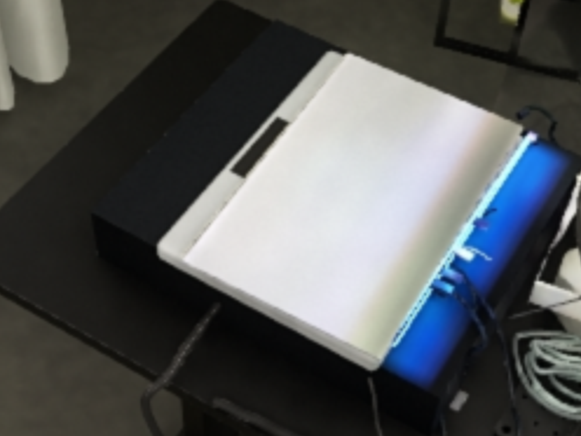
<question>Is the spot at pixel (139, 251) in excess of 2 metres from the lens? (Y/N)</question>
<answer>N</answer>
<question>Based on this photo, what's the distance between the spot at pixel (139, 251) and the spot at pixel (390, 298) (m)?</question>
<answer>0.32 metres</answer>
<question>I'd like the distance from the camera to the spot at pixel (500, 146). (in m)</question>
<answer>1.44 metres</answer>
